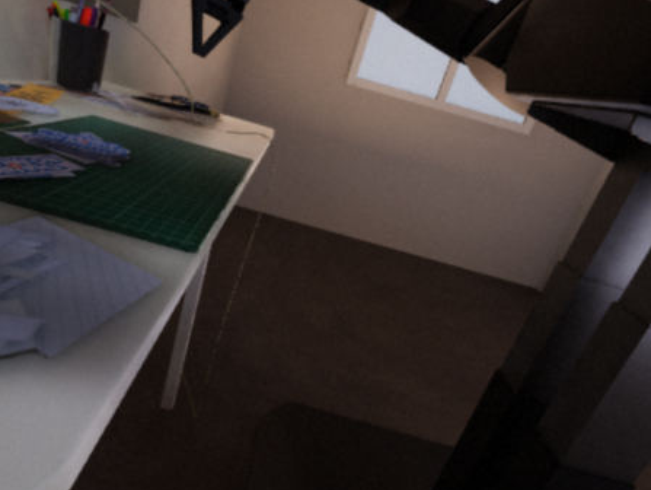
Give me the direct distance from the green cutting mat at 147,194 to the white lined paper sheet at 80,308. Answer in centimeters.
Answer: approx. 15.6 centimeters
Give the depth of the green cutting mat at 147,194 relative to the camera. Answer in centimeters.
Answer: approx. 30.7 centimeters
Would the point at 207,362 be more than 63 centimeters from the camera in this shot?
Answer: yes
How far is the white lined paper sheet at 80,308 from where the picture was taken? Answer in centimeters.
Answer: approx. 17.1 centimeters
How far into the scene is the point at 326,476, counting from the camera? Answer in centimeters.
Answer: approx. 77.2 centimeters
The point at 283,460 — depth? Answer in centimeters.
Answer: approx. 76.6 centimeters
Which is the closer of the two, the dark grey pen cup at 79,57 or the point at 0,277?
Answer: the point at 0,277
Quick one: depth of the point at 178,368? Answer in centimeters.
Answer: approx. 100.9 centimeters
